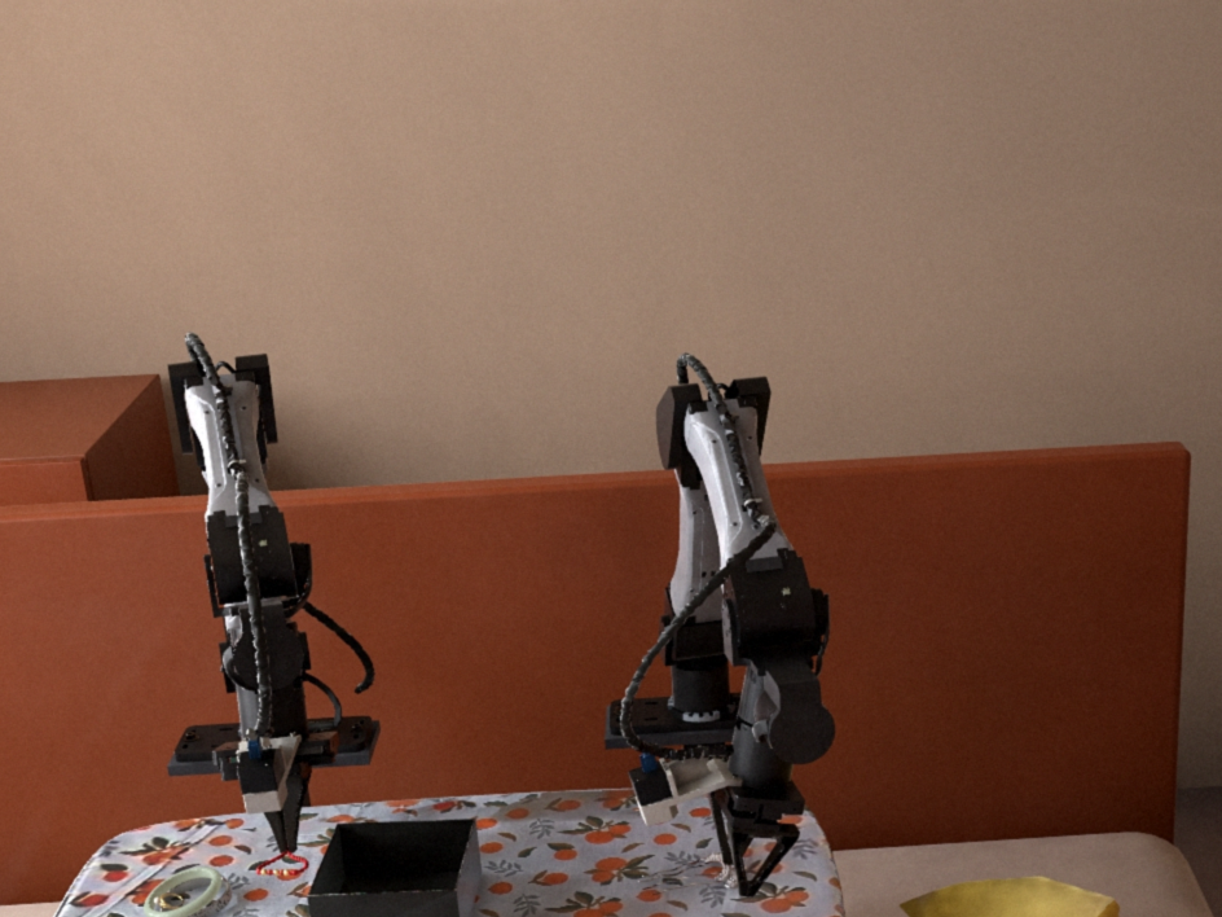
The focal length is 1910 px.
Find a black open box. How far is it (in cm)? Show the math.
Location: (394, 886)
Opposite edges: (310, 888), (478, 881)
Apparent span = √((478 - 310)² + (888 - 881)²) = 168 px
Real span ≈ 15.2 cm
Distance = focal length · real span / apparent span = 1910 · 15.2 / 168 = 172.8 cm
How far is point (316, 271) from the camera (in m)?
3.078
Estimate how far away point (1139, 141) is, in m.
3.086
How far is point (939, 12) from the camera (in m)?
2.988
